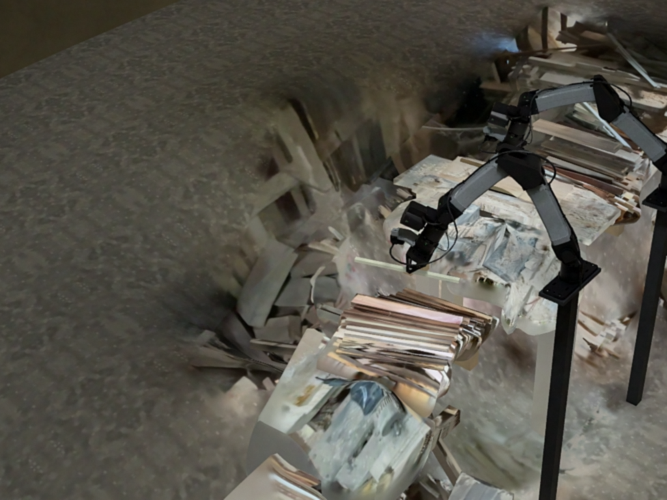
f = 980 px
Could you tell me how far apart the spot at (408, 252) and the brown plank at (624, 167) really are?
roughly 1.02 m
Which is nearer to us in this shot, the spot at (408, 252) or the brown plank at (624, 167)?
the spot at (408, 252)
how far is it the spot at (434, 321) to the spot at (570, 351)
roughly 0.43 m
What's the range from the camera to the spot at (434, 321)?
roughly 2.85 m
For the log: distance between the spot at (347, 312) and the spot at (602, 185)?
roughly 1.08 m
